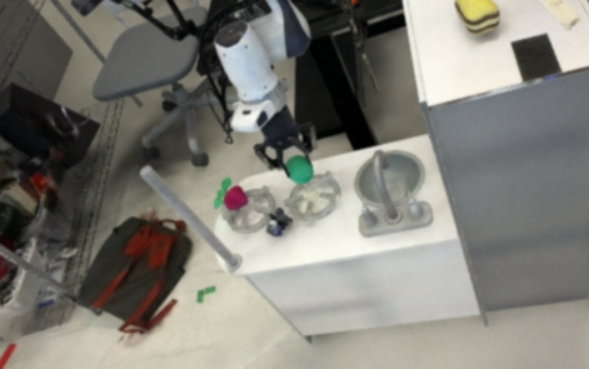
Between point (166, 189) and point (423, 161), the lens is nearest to point (166, 189).
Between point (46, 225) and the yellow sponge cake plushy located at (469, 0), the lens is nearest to the yellow sponge cake plushy located at (469, 0).
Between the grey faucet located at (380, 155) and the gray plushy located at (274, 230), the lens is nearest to the grey faucet.
